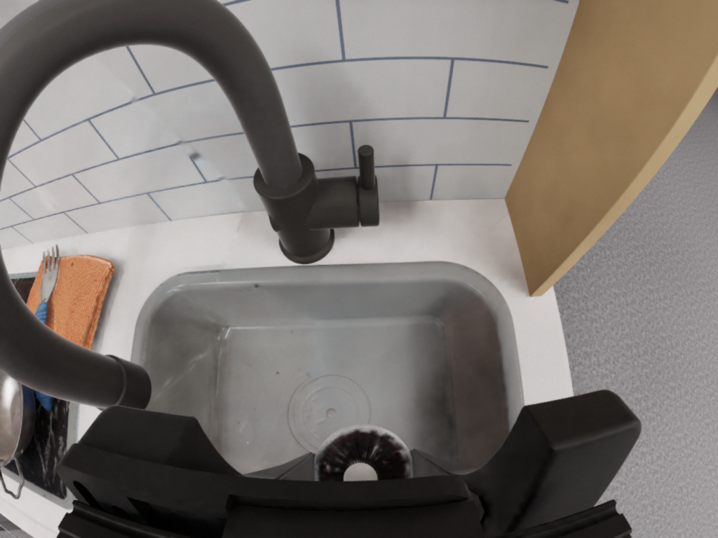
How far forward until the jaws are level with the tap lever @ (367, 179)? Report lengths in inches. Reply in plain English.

Moving straight along its axis, the tool tip reaches the level of the tap lever @ (367, 179) after 2.7 in.

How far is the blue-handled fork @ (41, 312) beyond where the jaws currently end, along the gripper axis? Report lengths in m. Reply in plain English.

Along the tool axis, the blue-handled fork @ (41, 312) sits beyond the tool tip by 0.066 m.

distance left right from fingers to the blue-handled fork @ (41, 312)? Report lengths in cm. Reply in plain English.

Lining my fingers up with the blue-handled fork @ (41, 312) takes a sideways move of 25.0 cm to the left.

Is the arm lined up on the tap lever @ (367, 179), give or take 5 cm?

no

